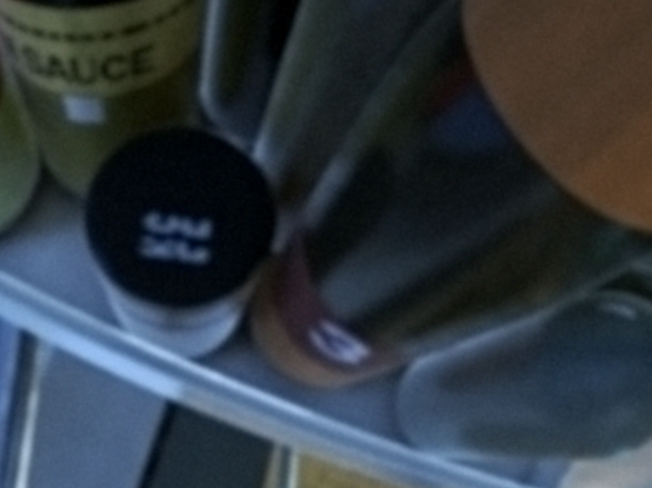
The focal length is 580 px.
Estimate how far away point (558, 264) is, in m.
0.072
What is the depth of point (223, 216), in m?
0.138
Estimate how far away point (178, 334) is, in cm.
15.9
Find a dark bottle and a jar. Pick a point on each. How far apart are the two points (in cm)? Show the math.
Dark bottle: pixel (122, 6), depth ≈ 11.7 cm
Jar: pixel (148, 233), depth ≈ 13.2 cm
Difference across the image ≈ 5.1 cm
Depth difference = 13.2 - 11.7 = 1.5 cm
Distance = √(difference across the image² + depth difference²) = √(5.1² + 1.5²) = 5.3 cm
